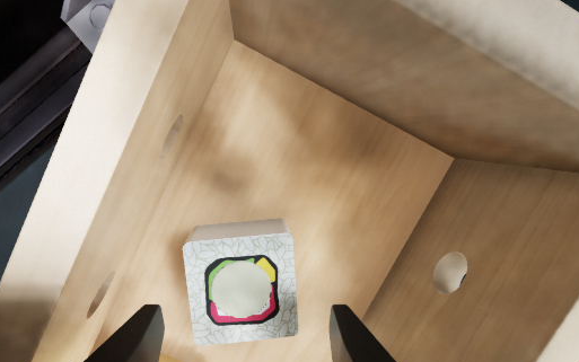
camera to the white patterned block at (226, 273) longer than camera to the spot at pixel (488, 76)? Yes.
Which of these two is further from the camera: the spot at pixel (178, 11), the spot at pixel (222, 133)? Looks like the spot at pixel (222, 133).
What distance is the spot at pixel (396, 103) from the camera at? I'd estimate 105 mm.
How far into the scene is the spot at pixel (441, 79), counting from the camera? Depth: 74 mm.
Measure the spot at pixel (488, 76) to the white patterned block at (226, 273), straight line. It comes to 88 mm.
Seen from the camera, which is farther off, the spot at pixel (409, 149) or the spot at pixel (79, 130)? The spot at pixel (409, 149) is further.
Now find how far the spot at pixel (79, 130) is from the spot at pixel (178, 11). It's about 26 mm.
